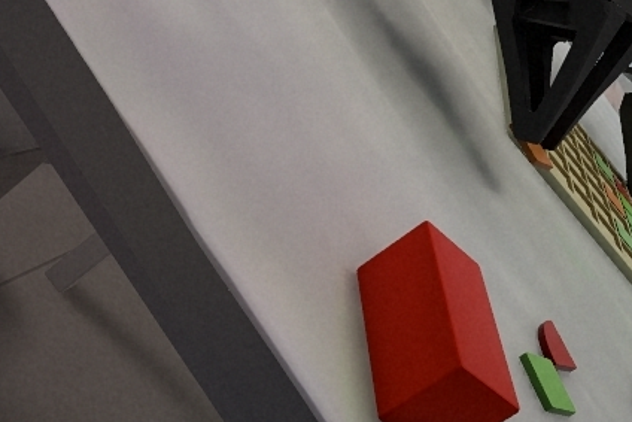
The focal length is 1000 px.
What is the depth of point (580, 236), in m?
0.628
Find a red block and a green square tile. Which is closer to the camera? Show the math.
Red block: pixel (446, 340), depth ≈ 27.2 cm
Green square tile: pixel (549, 397), depth ≈ 38.8 cm
Comparison: 27.2 < 38.8
Closer to the camera: red block
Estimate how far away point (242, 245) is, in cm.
26.8
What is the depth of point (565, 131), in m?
0.520
